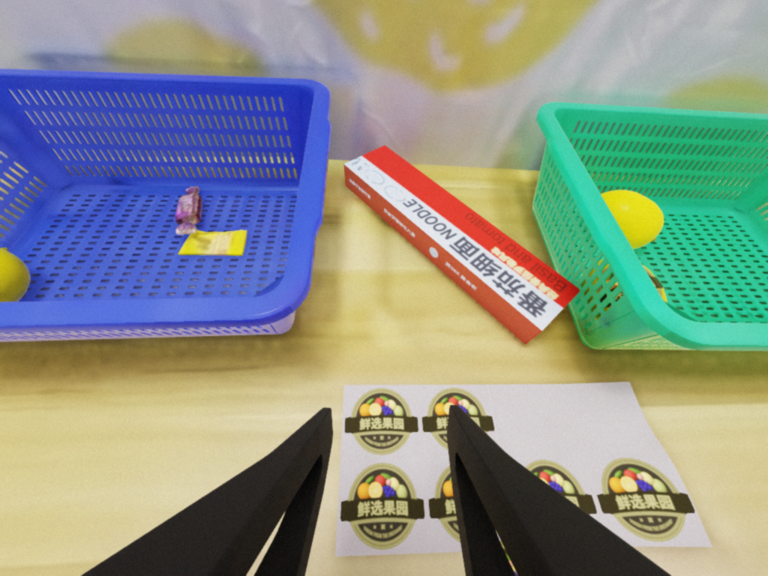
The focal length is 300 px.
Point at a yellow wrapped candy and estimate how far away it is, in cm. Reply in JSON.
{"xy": [237, 239], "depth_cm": 30.5}
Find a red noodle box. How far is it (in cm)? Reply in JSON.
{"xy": [528, 306], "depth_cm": 25.9}
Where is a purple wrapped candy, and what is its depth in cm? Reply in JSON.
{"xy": [187, 213], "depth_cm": 30.6}
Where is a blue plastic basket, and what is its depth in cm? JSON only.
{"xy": [77, 280], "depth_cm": 27.8}
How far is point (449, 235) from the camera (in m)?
0.30
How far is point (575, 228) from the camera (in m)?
0.27
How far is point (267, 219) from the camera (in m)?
0.33
